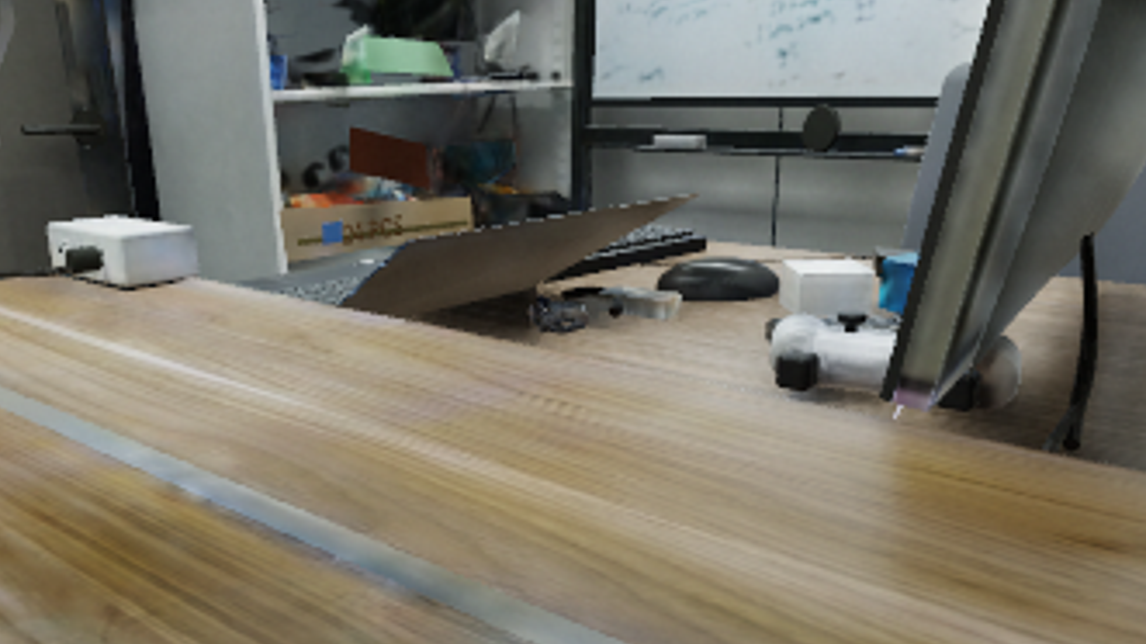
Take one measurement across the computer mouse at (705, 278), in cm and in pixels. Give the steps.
Actual span ≈ 11.5 cm
Edge pixels: (658, 278), (778, 278)
Span in pixels = 778 - 658 = 120 px
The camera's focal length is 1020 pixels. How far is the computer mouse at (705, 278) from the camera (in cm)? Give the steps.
Distance = focal length × actual span / span in pixels = 1020 × 11.5 / 120 = 97.8 cm
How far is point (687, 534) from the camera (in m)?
0.379
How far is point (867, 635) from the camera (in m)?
0.309
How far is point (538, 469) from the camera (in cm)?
44.7
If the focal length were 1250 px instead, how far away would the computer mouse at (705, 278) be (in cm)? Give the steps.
Distance = focal length × actual span / span in pixels = 1250 × 11.5 / 120 = 119.8 cm
